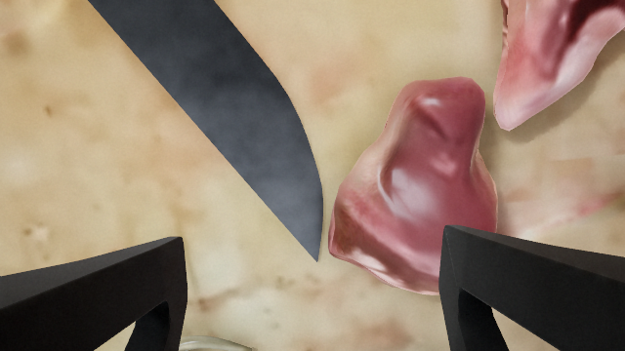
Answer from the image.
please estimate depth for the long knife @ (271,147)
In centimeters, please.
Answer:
approximately 18.8 cm
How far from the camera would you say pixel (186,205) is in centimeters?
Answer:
approximately 19.8 cm
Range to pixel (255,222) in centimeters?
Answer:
approximately 20.0 cm
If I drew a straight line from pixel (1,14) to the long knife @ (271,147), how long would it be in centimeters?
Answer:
approximately 9.0 cm
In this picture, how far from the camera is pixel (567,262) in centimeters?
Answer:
approximately 6.4 cm
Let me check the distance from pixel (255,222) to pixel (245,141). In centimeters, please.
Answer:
approximately 3.0 cm
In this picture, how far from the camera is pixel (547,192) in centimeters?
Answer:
approximately 19.6 cm
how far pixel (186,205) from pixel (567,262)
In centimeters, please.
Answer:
approximately 15.1 cm
